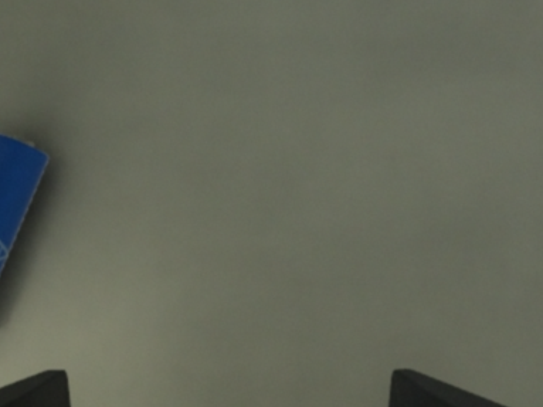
Say the depth of pixel (175, 139). I need it in mm. Leave out the unit.

178

please estimate depth for pixel (53, 322)
I need it in mm. Leave out the unit.

172

Tell me how far into the scene pixel (281, 270) sits, measured from the camera. I need it in mm. Leave out the unit.

173

Camera distance of pixel (60, 182) (mm)? Leave out the unit.

177

Camera-to-pixel (51, 251) range (mm)? Leave out the unit.

174

what is distance of pixel (133, 324) to the camera
I need it in mm. Leave out the unit.

171

